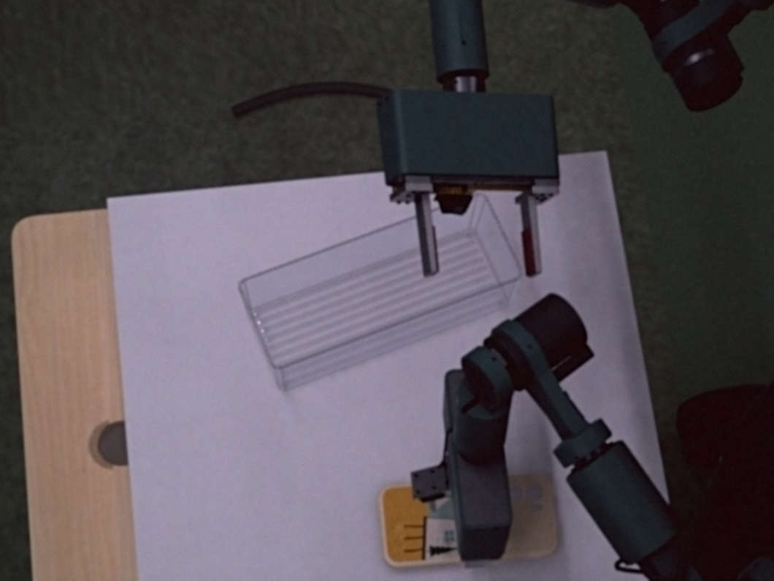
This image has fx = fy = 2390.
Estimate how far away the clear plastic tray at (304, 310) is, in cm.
231.9
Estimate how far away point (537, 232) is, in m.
2.041
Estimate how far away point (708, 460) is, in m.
2.957
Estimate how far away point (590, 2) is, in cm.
219.2
